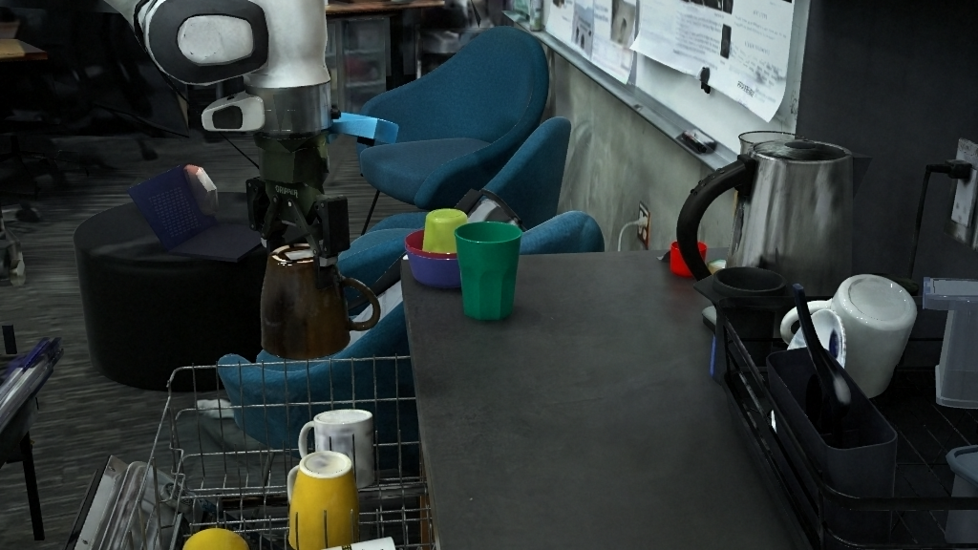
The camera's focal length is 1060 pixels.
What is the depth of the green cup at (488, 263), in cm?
142.8
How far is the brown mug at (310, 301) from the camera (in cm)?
115.8
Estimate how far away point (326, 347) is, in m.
1.151
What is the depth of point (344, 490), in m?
1.268
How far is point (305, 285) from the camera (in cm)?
112.5
